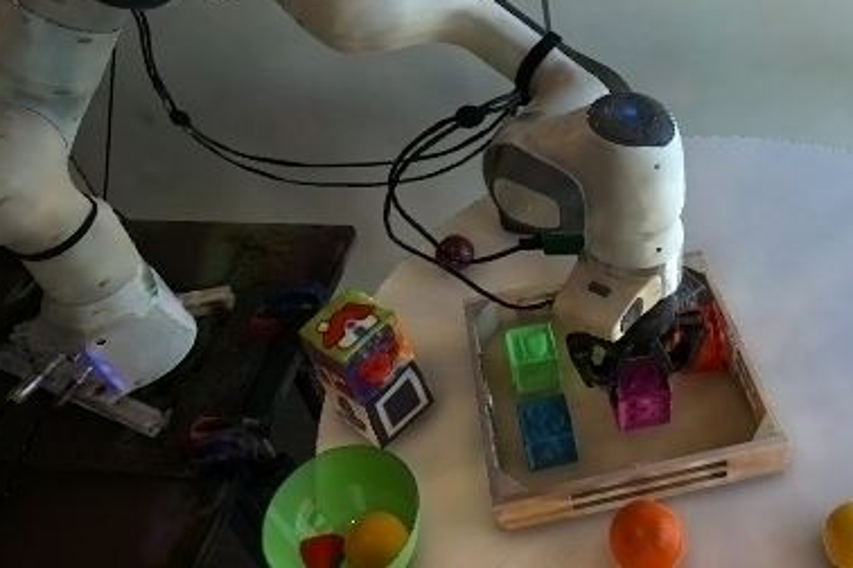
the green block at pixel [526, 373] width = 5.4 cm
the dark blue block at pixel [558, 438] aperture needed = 5.2 cm
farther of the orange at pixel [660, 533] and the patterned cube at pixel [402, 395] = the patterned cube
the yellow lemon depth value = 77.7 cm
